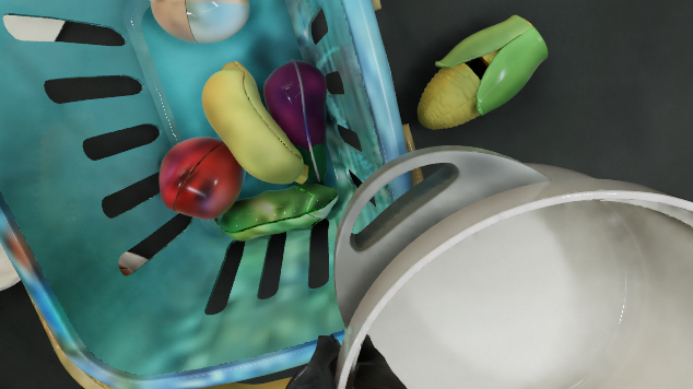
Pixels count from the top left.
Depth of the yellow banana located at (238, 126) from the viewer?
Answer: 25 cm from the camera.
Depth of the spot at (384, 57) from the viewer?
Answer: 17 cm from the camera.
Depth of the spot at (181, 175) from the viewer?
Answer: 26 cm from the camera.
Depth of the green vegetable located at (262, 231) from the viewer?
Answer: 30 cm from the camera.
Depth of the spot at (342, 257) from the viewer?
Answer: 10 cm from the camera.
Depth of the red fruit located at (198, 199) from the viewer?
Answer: 26 cm from the camera.
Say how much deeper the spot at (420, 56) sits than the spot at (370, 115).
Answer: Just about 11 cm.
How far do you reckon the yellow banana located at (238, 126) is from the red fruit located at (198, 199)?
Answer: Estimated: 5 cm.
